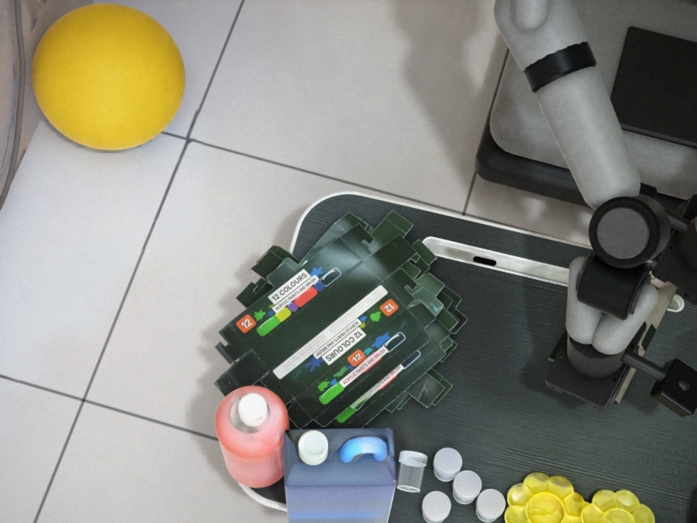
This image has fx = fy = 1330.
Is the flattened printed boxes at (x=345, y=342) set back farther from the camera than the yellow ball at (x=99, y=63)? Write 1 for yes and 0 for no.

0

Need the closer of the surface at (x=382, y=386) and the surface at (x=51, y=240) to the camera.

surface at (x=382, y=386)

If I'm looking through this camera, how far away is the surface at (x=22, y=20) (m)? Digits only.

1.71

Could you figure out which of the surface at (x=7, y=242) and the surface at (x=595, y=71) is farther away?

surface at (x=7, y=242)

